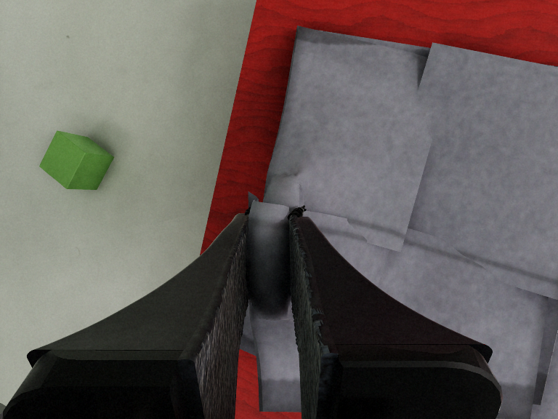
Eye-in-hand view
**Question:** What is the depth value of point x=352, y=215? Give it in inches. Round it.
**Answer:** 5 inches

**Question:** What is the depth value of the green block at x=61, y=162? Give it in inches. Round it.
**Answer:** 11 inches

**Question:** How far does point x=536, y=270 lie from the point of view of this shot? Give it in inches. Round it.
**Answer:** 5 inches

**Question:** Which lies at the greater depth: point x=89, y=57 or point x=555, y=69?
**Answer:** point x=89, y=57

**Question:** the depth at point x=219, y=210? Give it in inches. Round it.
**Answer:** 8 inches

**Question:** depth from camera for point x=349, y=9
Give it in inches. Round it.
**Answer:** 7 inches

**Question:** How far away from the viewer does point x=548, y=70 sit? Give it in inches. Round it.
**Answer:** 6 inches

